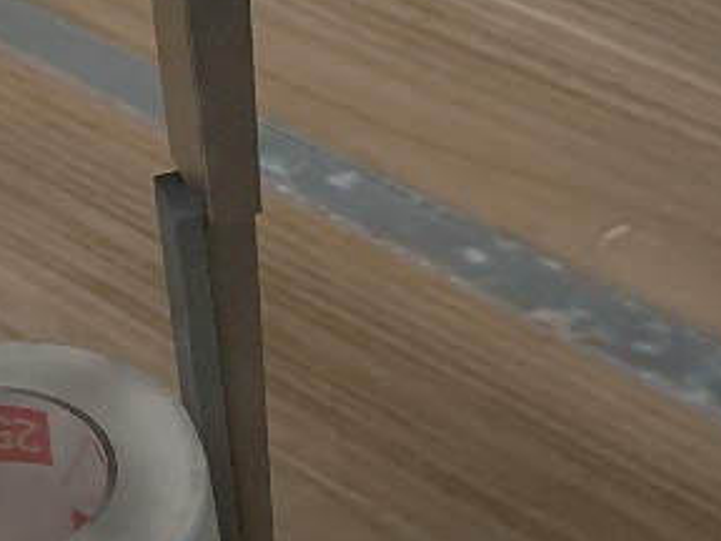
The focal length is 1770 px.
What's the depth of the spot at pixel (329,139) in this frame? -> 42.4 centimetres
The spot at pixel (396,296) — depth? -> 38.4 centimetres
22 centimetres — is the spot at pixel (607,274) closer than that to the camera? True or false? -> false
From this vantage point, how far off is the spot at pixel (118,16)? -> 45.6 centimetres
Let me check the distance from the spot at pixel (153,286) to the spot at pixel (504,249). -> 8.0 centimetres
